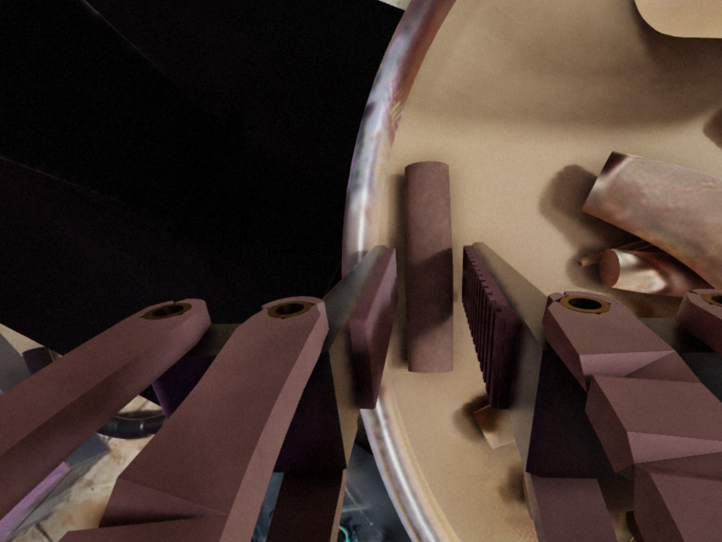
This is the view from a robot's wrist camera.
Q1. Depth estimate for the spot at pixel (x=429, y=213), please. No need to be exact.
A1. 0.11 meters

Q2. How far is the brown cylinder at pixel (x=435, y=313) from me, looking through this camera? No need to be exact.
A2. 0.11 meters

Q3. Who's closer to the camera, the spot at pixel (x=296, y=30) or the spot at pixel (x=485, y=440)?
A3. the spot at pixel (x=485, y=440)

